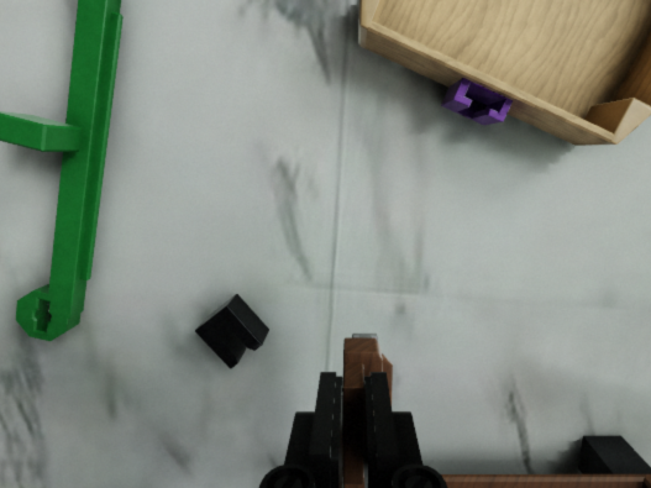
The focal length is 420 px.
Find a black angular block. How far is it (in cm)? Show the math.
Position in the image: (220, 332)
Opposite edges: (215, 311), (248, 348)
Apparent span = √((248 − 215)² + (348 − 311)²) = 50 px
Physical span ≈ 2.7 cm
Depth = focal length × physical span / apparent span = 420 × 2.7 / 50 = 22.7 cm
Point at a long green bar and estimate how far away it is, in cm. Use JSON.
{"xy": [71, 224], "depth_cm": 21.8}
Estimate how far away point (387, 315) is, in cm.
24.3
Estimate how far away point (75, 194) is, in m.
0.215
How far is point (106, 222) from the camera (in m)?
0.231
